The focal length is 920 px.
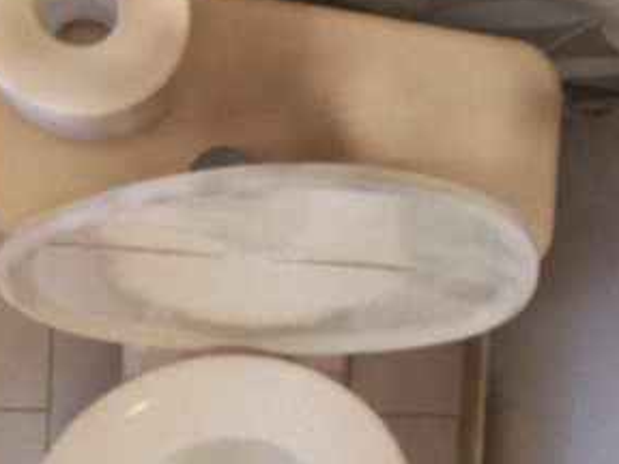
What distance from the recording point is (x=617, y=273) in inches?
37.08

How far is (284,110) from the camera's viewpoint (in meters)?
0.63

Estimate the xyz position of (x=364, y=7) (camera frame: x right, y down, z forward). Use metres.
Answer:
(0.044, -0.165, 0.717)

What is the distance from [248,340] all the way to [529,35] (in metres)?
0.38

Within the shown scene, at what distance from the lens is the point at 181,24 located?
20.41 inches

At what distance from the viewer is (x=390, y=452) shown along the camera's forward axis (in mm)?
897

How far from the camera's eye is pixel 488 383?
1.29 m

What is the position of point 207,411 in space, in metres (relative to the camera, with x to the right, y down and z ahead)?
(-0.093, 0.167, 0.873)

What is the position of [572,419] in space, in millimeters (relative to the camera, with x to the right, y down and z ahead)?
(300, 214, 1014)

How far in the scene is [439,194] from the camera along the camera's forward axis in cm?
48.4

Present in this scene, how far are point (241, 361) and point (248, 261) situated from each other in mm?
267

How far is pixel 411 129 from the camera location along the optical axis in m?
0.65

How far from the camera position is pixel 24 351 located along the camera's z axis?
1.27 metres

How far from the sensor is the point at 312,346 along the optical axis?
899mm
